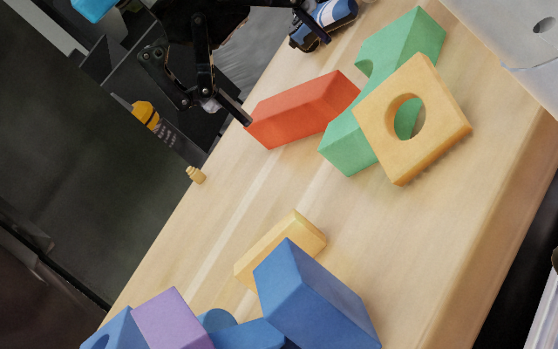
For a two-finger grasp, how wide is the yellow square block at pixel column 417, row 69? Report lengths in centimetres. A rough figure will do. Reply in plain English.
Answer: I'd put it at 8 centimetres.
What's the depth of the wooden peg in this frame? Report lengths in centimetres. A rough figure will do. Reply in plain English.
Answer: Maybe 130 centimetres.
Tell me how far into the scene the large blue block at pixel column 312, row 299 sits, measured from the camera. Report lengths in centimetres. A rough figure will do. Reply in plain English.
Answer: Maybe 74 centimetres.
